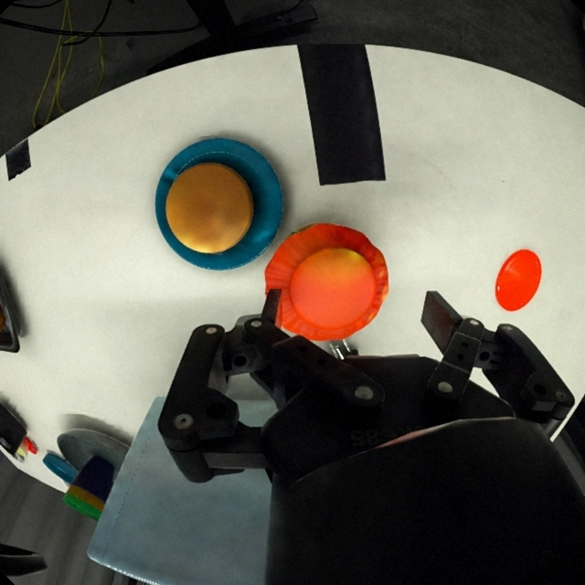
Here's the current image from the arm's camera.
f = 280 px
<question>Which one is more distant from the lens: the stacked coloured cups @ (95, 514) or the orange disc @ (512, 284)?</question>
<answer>stacked coloured cups</answer>
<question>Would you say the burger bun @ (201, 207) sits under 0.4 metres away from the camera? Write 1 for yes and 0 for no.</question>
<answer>1</answer>
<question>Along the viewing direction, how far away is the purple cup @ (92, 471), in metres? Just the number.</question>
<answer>0.324</answer>
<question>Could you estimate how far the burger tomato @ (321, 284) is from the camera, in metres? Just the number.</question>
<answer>0.165</answer>
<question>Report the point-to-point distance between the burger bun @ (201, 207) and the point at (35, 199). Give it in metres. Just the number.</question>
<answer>0.203</answer>
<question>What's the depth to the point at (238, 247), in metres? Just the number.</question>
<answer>0.204</answer>
